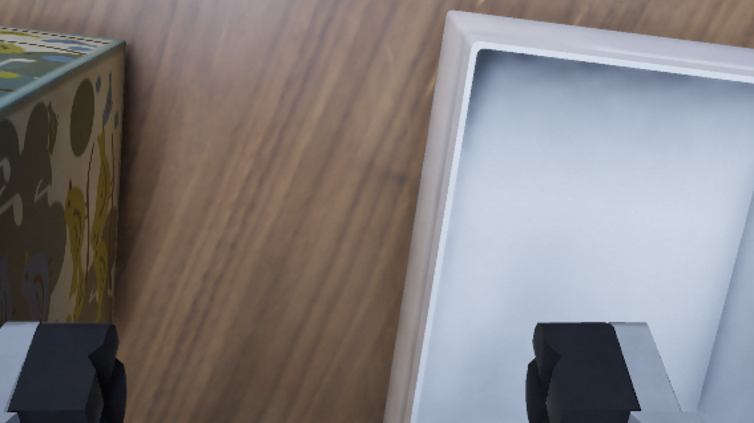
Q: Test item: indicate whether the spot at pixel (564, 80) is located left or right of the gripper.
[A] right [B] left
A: A
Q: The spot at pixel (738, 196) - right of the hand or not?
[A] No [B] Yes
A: B
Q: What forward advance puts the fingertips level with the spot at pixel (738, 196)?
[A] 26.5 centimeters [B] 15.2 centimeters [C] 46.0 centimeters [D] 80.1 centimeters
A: B
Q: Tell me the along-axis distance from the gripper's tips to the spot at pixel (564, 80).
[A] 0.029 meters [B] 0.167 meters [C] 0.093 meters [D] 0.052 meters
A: B
